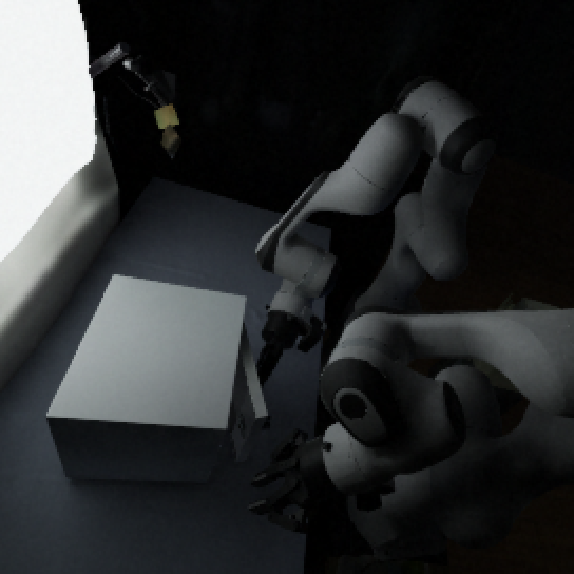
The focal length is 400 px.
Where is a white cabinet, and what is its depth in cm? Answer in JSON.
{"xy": [178, 397], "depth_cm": 58.6}
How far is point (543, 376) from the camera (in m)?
0.385
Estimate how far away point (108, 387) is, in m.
0.563
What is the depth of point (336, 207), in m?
0.728
